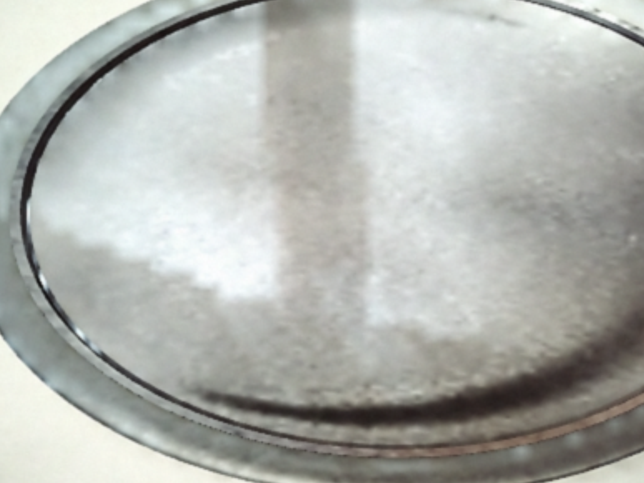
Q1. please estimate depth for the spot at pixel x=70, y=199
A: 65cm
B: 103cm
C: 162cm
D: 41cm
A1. A

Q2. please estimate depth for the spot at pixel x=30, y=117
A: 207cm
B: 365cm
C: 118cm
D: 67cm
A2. D

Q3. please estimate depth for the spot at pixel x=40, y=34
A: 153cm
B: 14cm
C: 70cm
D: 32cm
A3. C

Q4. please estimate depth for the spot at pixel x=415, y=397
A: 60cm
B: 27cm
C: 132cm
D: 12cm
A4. A

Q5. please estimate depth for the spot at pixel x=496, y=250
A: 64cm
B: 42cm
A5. A

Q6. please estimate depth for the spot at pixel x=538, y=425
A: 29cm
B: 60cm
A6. B

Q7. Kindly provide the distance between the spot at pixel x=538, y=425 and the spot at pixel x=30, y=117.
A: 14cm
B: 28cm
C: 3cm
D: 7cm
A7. A

